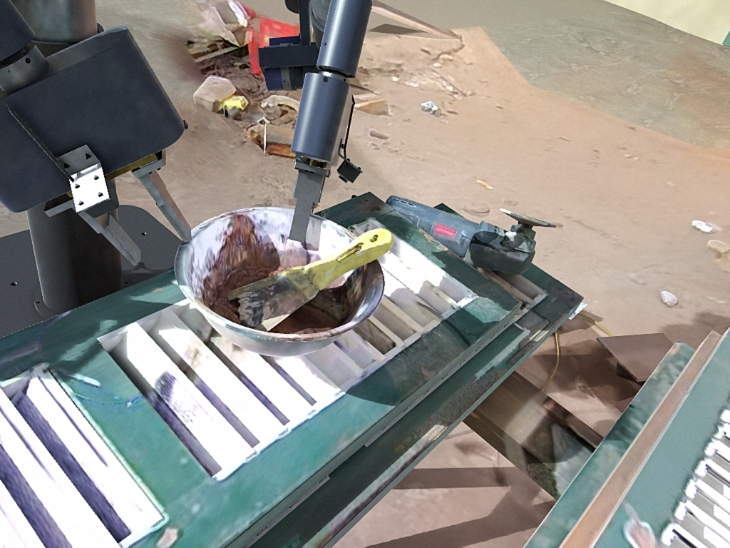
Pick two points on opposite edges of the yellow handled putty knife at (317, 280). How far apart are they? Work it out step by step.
Physical size ≈ 17.8 cm
Edge pixels: (238, 316), (388, 250)
Size in the image = √((388 − 238)² + (316 − 250)²) = 164 px
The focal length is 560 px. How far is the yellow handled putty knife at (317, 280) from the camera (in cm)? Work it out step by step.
Depth = focal length × physical size / size in the image = 560 × 17.8 / 164 = 60.8 cm
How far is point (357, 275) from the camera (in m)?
0.65
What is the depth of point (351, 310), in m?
0.63
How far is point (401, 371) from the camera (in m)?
0.70
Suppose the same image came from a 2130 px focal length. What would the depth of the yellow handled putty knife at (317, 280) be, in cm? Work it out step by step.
Depth = focal length × physical size / size in the image = 2130 × 17.8 / 164 = 231.2 cm
